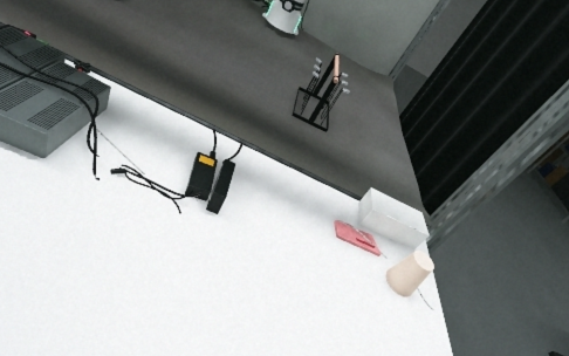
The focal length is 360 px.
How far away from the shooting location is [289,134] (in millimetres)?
1090

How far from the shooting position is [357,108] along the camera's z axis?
1.493m

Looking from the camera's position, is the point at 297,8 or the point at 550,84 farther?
the point at 297,8

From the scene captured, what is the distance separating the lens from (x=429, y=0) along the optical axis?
1763mm

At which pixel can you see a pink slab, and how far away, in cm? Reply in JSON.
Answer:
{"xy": [355, 237], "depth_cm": 86.8}

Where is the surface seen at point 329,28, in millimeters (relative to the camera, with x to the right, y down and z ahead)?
(248, -798, 1923)

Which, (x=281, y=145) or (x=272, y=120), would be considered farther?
(x=272, y=120)

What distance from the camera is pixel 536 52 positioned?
40.36 inches

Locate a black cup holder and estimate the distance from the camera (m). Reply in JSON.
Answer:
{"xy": [313, 118], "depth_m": 1.181}

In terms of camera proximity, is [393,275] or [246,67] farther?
[246,67]

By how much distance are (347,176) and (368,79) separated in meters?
0.979

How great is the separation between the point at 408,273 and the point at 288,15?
1.321 metres

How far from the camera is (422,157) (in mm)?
1432

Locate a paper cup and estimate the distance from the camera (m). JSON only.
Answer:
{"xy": [418, 271], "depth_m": 0.764}

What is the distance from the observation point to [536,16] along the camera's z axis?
3.619 feet

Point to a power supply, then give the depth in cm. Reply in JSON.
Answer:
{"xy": [33, 108], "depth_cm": 66.0}

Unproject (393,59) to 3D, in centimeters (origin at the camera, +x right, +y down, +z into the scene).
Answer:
(61.0, -65.5, 195.4)

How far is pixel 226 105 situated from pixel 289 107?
0.254 metres

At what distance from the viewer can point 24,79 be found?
70.2cm

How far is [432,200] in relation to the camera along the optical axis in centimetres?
119.8

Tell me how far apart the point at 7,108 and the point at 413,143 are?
4.561ft

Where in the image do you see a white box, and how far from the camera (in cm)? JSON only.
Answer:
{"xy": [405, 224], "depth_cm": 90.6}
